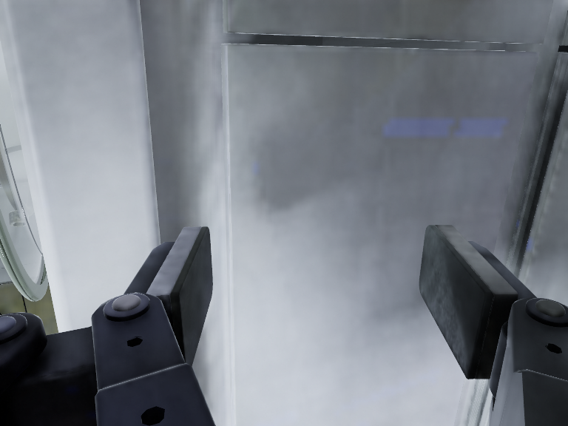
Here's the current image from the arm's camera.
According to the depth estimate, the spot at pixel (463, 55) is 180 millimetres from the camera.
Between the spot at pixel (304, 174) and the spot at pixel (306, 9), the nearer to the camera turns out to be the spot at pixel (306, 9).
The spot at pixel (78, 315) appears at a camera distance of 142 millimetres.
